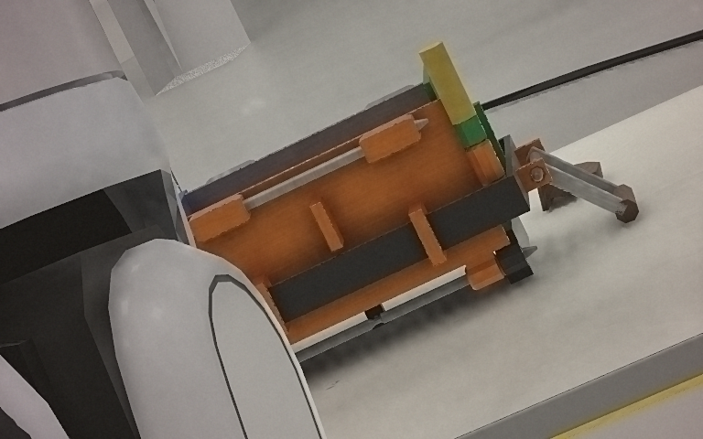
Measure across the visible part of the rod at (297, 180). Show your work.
True size ≈ 7.2 cm
Edges: (244, 206), (362, 150)
Apparent size = √((362 - 244)² + (206 - 150)²) = 131 px
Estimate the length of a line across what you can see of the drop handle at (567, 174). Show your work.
True size ≈ 7.2 cm
Edges: (528, 155), (638, 210)
Apparent size = √((638 - 528)² + (210 - 155)²) = 123 px
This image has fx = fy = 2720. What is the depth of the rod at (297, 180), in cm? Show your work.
Distance from the camera = focal length × true size / apparent size = 2720 × 7.2 / 131 = 149.5 cm
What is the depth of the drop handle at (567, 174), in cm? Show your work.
Distance from the camera = focal length × true size / apparent size = 2720 × 7.2 / 123 = 159.2 cm
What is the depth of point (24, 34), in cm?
102.1
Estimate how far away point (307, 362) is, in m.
1.573
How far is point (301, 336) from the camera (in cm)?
151.5
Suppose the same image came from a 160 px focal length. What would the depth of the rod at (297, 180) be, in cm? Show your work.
Distance from the camera = focal length × true size / apparent size = 160 × 7.2 / 131 = 8.8 cm
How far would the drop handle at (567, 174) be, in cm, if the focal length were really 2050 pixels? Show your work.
Distance from the camera = focal length × true size / apparent size = 2050 × 7.2 / 123 = 120.0 cm
